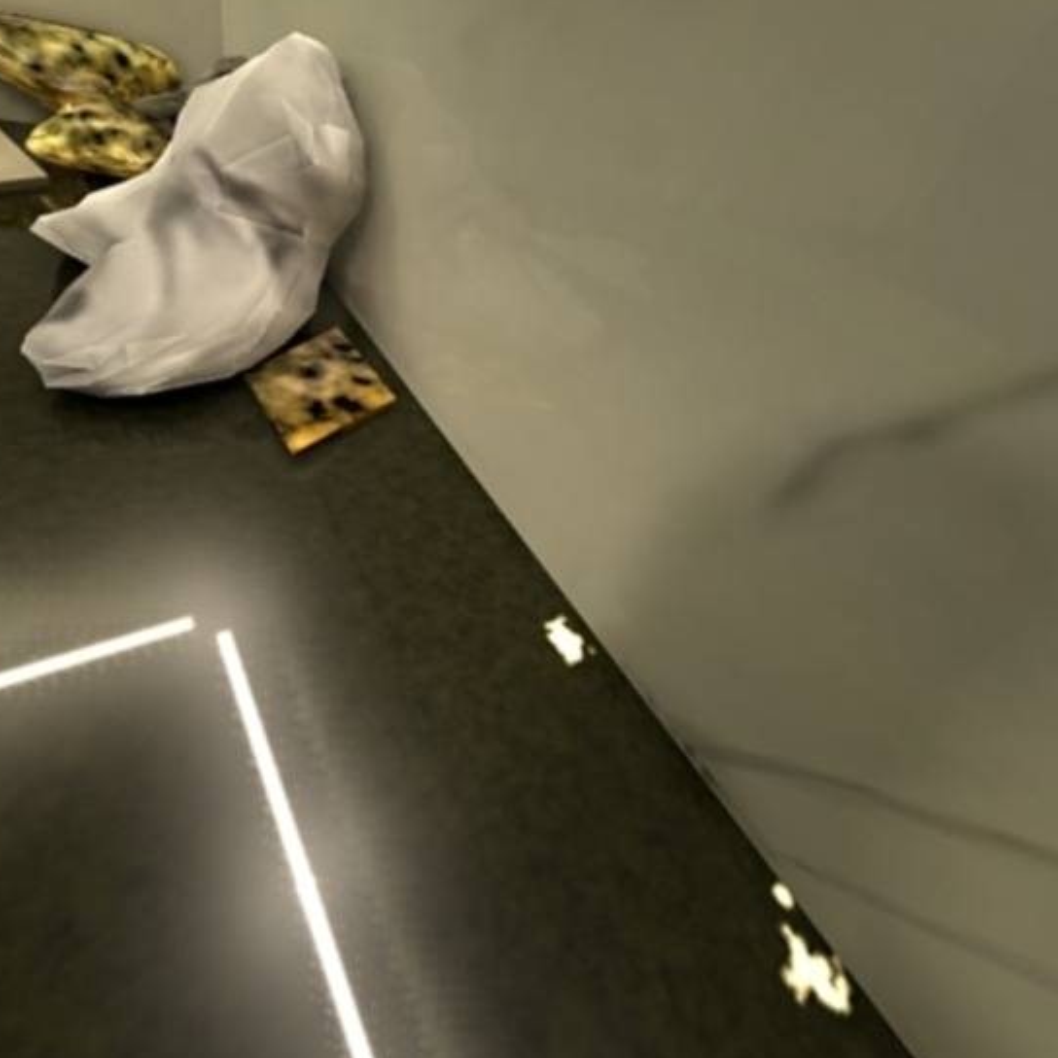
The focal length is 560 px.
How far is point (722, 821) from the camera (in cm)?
17.0
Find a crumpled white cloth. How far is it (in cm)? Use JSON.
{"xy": [255, 214], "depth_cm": 26.2}
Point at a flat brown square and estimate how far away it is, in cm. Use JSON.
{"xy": [316, 393], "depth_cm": 26.1}
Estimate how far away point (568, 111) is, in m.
0.170
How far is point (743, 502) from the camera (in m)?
0.148
